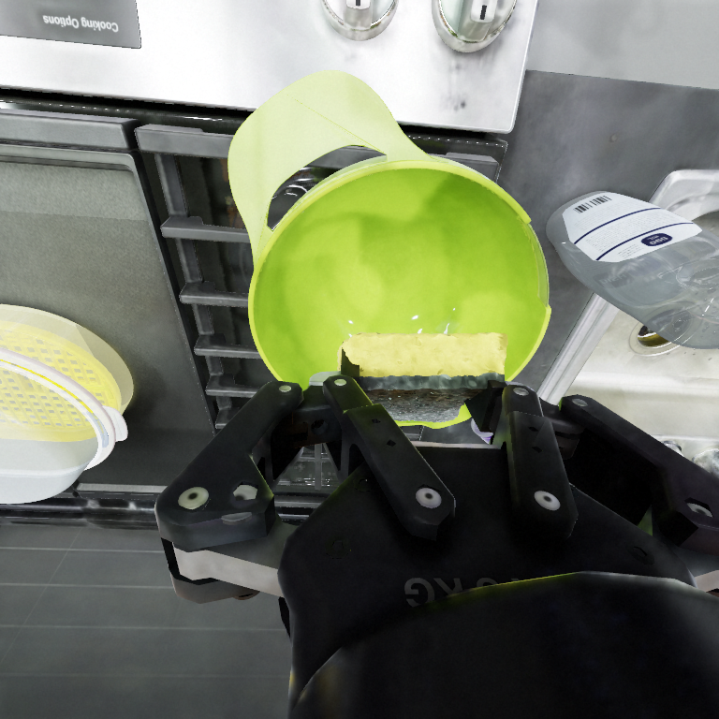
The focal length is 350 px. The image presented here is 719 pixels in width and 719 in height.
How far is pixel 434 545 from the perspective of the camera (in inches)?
2.73

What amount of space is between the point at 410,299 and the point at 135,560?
58.0cm

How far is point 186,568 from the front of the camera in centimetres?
7.4

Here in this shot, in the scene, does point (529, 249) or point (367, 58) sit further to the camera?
point (367, 58)

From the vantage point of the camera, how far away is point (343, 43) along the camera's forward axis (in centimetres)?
22.6

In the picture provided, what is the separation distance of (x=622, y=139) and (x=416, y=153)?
28.8 centimetres

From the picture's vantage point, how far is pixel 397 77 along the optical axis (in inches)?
9.20

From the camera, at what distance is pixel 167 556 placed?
7.6 centimetres

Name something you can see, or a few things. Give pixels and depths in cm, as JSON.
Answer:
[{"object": "green mixing bowl", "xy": [413, 260], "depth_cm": 27.8}, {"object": "clear dish soap bottle", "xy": [608, 228], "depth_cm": 29.5}, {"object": "grate", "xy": [200, 293], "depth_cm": 30.8}, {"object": "plastic container", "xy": [112, 388], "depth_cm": 34.2}, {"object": "sponge", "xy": [413, 365], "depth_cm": 14.0}]

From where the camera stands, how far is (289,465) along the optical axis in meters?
0.118

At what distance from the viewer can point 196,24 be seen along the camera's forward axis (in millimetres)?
220

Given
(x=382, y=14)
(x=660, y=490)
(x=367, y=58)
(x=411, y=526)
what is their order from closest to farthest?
(x=411, y=526) < (x=660, y=490) < (x=382, y=14) < (x=367, y=58)

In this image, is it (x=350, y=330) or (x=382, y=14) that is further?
(x=350, y=330)

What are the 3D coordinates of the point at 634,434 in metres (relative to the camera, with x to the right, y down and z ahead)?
(0.083, 0.023, 0.105)

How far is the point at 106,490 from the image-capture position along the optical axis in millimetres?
508

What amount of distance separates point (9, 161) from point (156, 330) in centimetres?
15.3

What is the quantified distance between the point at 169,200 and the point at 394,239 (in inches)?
7.12

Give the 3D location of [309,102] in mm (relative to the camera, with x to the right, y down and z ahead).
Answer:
(-22, -114, 154)
